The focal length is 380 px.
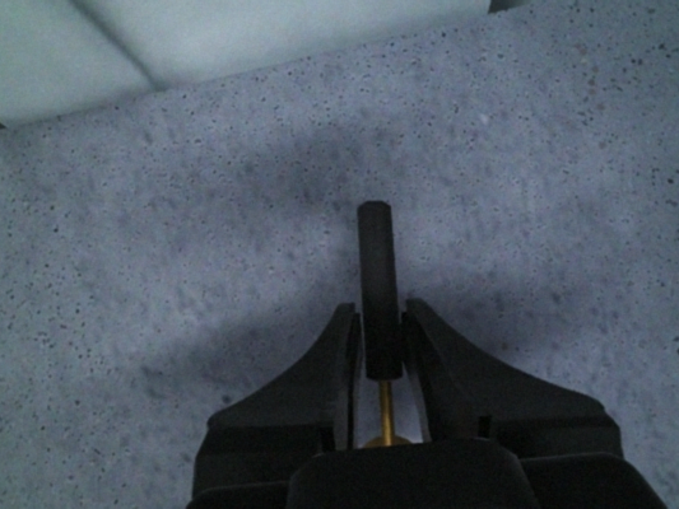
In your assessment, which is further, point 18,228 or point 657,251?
point 18,228

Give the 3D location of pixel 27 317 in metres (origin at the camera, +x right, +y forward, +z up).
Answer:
(-0.138, 0.176, -0.028)

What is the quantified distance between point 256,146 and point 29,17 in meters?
0.093

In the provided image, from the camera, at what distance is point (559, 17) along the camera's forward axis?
187 millimetres

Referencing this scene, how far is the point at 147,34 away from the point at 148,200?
0.249ft

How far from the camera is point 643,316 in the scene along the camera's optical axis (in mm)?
156

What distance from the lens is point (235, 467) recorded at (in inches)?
1.95

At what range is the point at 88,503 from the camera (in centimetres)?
15.8

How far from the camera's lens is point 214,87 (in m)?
0.193

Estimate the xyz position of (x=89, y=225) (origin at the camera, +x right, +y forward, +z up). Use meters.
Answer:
(-0.115, 0.183, 0.013)

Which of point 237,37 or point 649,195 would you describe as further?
point 237,37

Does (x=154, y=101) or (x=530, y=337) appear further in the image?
(x=154, y=101)

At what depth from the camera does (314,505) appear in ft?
0.094

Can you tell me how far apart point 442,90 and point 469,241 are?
7.5 centimetres

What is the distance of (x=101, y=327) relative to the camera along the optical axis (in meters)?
0.172

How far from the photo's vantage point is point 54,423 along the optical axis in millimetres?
166

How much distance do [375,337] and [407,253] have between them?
0.209 feet

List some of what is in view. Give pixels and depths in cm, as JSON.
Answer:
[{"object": "snuffer", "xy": [370, 223], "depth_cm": 12.0}]
